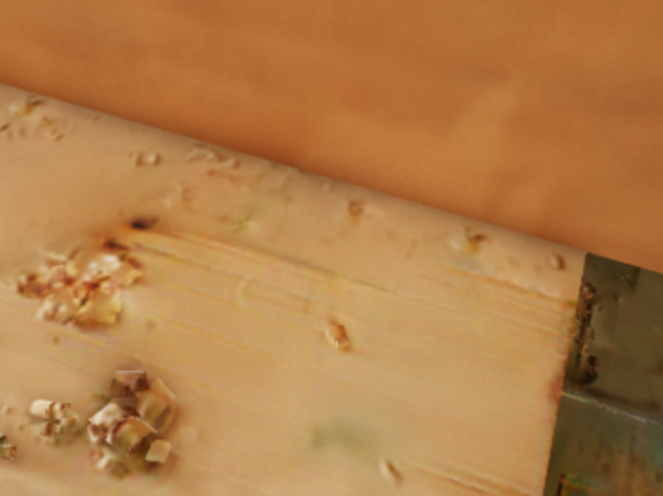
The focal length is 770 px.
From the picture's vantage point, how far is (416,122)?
1.135 ft

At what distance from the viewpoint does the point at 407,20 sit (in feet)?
1.001

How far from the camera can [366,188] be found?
1.288ft

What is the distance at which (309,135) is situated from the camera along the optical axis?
1.235ft

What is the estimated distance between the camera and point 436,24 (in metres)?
0.302

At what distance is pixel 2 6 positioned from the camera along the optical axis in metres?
0.380

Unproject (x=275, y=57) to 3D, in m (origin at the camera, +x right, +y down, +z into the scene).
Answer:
(-0.026, -0.087, 0.344)

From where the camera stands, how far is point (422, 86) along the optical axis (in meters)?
0.329

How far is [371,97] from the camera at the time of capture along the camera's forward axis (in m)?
0.343

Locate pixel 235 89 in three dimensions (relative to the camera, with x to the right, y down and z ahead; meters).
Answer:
(-0.047, -0.077, 0.370)

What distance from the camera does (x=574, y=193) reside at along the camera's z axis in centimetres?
34.7
